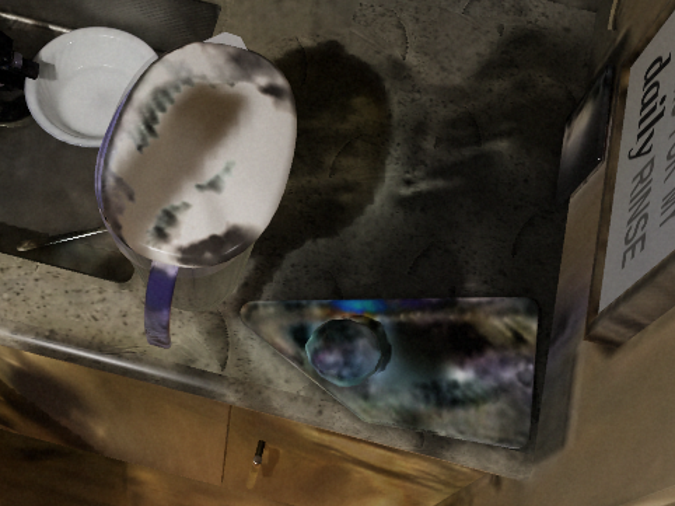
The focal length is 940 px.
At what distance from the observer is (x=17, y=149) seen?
3.947ft

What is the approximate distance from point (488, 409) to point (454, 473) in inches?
8.00

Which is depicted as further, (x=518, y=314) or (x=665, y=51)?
(x=518, y=314)

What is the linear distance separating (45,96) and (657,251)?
81.3 centimetres

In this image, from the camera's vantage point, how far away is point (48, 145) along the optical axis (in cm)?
121.1

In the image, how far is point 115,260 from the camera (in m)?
1.160

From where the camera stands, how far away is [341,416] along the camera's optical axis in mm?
967

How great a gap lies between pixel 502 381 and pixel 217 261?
0.384 meters

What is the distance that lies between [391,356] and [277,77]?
330 millimetres

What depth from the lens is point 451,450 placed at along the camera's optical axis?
971 millimetres

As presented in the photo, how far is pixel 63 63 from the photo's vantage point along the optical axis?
123.2 centimetres

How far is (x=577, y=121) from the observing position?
1.087 metres

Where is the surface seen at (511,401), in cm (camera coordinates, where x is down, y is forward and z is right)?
(15.4, 98.4, 18.0)

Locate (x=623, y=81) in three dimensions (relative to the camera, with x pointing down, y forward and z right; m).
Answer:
(-0.162, 0.914, 0.272)

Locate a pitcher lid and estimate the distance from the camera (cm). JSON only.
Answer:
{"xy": [213, 187], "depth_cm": 75.7}

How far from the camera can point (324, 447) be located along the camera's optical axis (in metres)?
1.186
